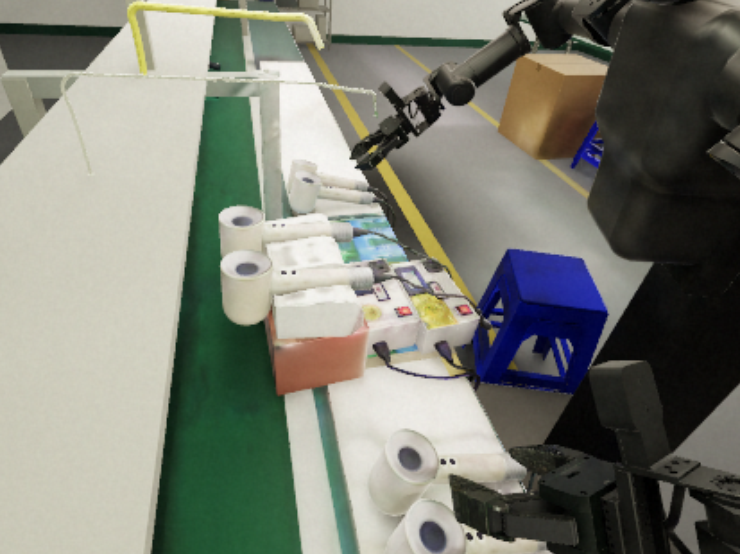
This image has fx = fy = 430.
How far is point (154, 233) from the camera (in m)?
0.43
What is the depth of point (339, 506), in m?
0.63
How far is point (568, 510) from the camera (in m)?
0.35
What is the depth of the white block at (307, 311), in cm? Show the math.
Real size ~ 14.6 cm
Edge pixels: (272, 313), (363, 310)
Size in pixels = sqrt((363 - 272)**2 + (313 - 310)**2) = 91 px
Depth = focal length * real size / size in pixels = 430 * 14.6 / 91 = 69.0 cm
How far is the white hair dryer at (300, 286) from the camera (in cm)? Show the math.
Real size ~ 24.1 cm
Edge pixels: (222, 286), (372, 286)
Size in pixels = 372 - 222 = 150 px
Depth = focal length * real size / size in pixels = 430 * 24.1 / 150 = 69.1 cm
